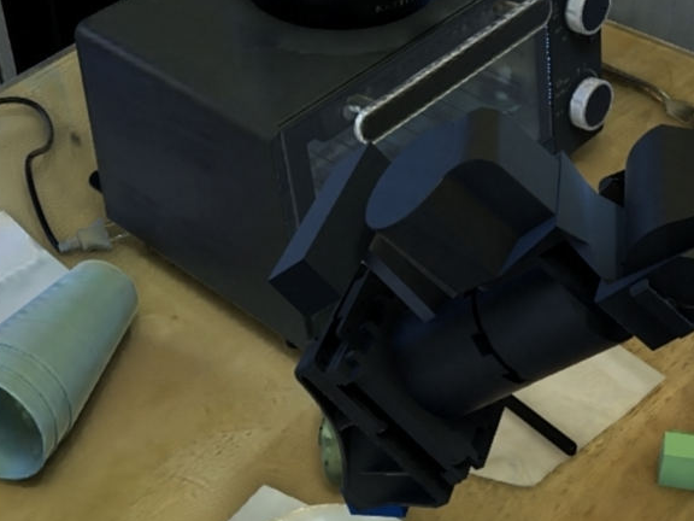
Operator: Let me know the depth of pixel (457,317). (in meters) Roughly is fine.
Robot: 0.60 m.
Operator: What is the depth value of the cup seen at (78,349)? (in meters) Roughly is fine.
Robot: 0.91 m.
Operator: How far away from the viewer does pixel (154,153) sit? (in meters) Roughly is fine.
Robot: 0.96 m.
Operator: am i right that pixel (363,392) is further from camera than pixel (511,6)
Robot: No.
